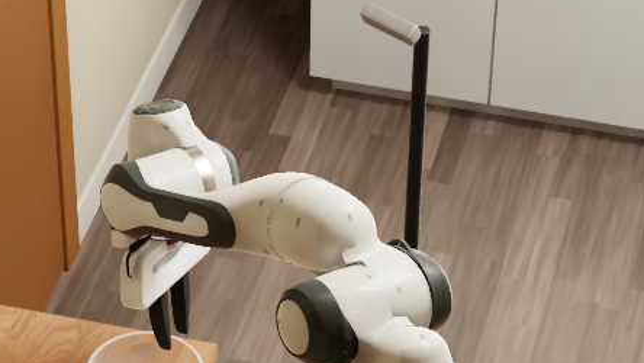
Relative to the camera, the spot at (305,202) sits at a depth of 3.03 meters.
Along the camera's viewing axis, the spot at (16,50) is 4.55 meters out.
The depth gap between the spot at (314,179) and the farther spot at (19,215) is 1.64 meters.
The camera sees the spot at (222,343) at a depth of 4.96 meters.
The z-distance from the camera to the spot at (86,270) is 5.12 meters.
In this image, the depth of the spot at (231,318) is roughly 5.01 meters.
